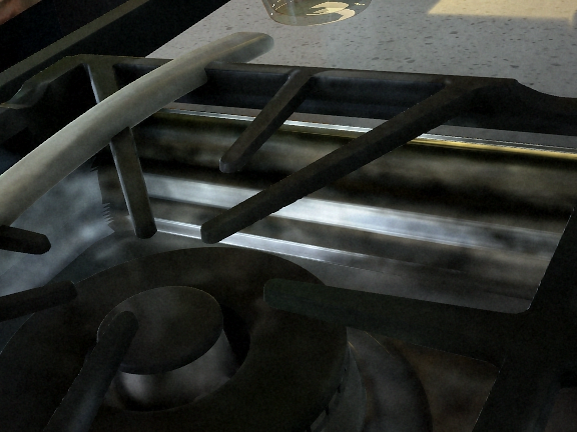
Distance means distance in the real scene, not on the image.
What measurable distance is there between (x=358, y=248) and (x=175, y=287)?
102 millimetres

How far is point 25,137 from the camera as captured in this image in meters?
0.40

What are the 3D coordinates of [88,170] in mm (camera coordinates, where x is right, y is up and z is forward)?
(-97, 22, 429)

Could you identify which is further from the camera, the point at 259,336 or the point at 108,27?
the point at 108,27

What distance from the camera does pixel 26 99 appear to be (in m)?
0.40

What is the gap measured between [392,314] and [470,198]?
5.53 inches

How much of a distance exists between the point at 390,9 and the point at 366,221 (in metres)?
0.23

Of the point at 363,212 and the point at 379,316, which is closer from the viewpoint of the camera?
the point at 379,316

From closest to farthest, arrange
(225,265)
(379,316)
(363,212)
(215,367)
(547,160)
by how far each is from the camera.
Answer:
(379,316) < (215,367) < (225,265) < (547,160) < (363,212)

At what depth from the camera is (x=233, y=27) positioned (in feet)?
1.86

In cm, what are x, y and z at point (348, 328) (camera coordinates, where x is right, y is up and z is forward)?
(2.2, -4.2, 33.1)

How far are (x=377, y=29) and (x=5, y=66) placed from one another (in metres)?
0.46

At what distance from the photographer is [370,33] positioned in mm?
523

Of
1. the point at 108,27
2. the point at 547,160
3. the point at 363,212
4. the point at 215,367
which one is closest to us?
the point at 215,367

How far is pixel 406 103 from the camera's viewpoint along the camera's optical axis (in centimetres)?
35.4

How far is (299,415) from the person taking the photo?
247 mm

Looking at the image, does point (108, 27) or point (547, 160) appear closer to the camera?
point (547, 160)

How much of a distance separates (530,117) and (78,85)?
209 mm

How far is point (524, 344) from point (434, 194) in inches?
6.18

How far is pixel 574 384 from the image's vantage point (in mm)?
203

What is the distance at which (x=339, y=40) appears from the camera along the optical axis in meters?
0.52

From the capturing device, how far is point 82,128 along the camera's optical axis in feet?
1.10

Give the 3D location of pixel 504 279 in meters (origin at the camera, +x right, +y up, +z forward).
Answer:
(0.081, -0.024, 0.339)
